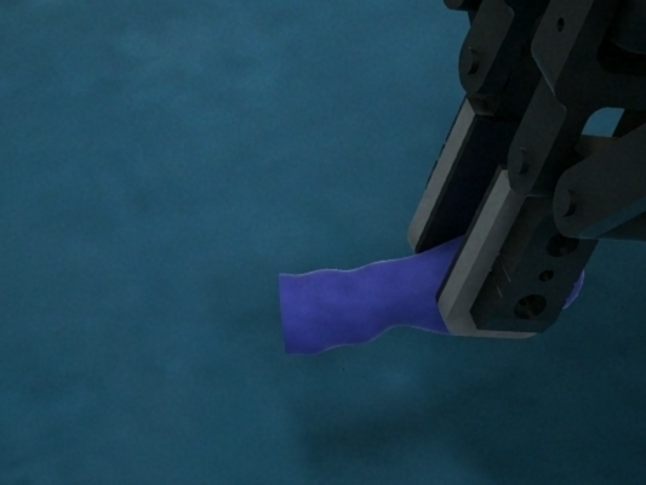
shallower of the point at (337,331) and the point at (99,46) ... the point at (337,331)
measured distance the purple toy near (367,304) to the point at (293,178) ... 7.9 cm
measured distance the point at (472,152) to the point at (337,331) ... 4.3 cm
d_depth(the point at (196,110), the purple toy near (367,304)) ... 9.1 cm
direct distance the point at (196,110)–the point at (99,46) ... 3.3 cm
